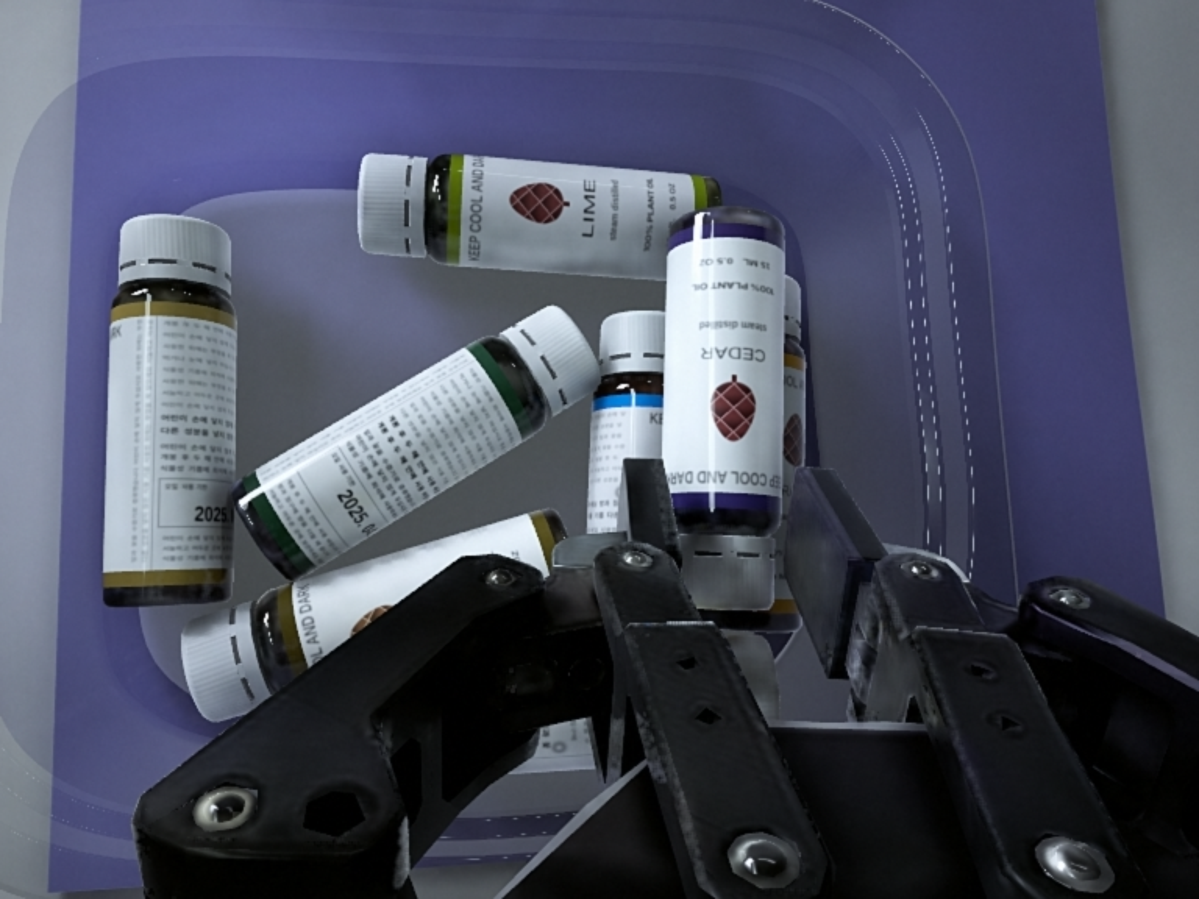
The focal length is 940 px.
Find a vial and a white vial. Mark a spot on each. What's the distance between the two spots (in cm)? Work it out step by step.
Vial: pixel (722, 255), depth ≈ 18.0 cm
White vial: pixel (188, 405), depth ≈ 18.3 cm
Gap in the image plane ≈ 10.8 cm
Depth gap = 18.3 − 18.0 = 0.3 cm
Distance = √(gap in the image plane² + depth gap²) = √(10.8² + 0.3²) = 10.8 cm
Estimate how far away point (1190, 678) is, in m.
0.110
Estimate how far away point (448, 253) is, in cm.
20.1
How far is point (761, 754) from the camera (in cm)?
8.8
